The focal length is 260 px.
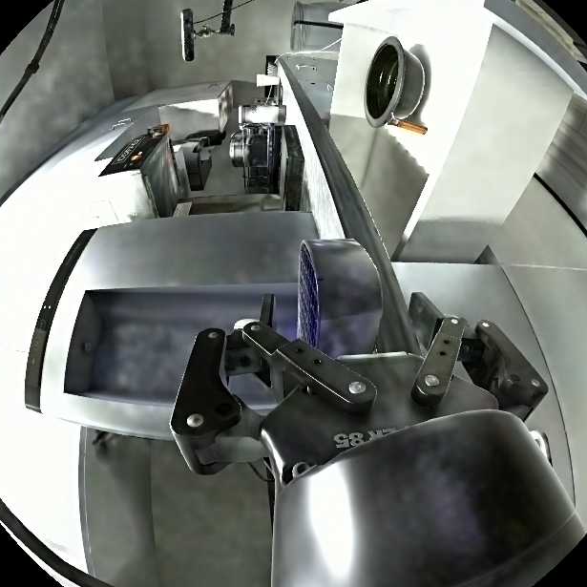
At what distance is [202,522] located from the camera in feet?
1.635

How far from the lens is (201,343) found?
0.338ft

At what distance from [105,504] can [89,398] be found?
39.8 centimetres

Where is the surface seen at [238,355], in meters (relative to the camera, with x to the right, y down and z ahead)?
(-0.024, 0.027, 0.111)

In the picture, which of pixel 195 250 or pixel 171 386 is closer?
pixel 171 386

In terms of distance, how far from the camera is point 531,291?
0.235 meters

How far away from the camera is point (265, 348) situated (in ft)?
0.331

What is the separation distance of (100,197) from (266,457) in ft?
3.418

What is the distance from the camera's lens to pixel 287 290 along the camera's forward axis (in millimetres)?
305

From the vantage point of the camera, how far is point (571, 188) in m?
0.418

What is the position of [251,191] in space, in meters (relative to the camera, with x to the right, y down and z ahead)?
(-0.217, -0.523, 1.257)

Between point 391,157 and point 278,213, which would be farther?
point 391,157

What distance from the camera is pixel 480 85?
0.111 metres

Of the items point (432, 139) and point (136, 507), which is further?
point (136, 507)

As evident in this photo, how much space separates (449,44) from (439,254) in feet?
1.098

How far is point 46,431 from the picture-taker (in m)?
0.309

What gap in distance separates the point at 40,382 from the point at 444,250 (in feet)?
1.710

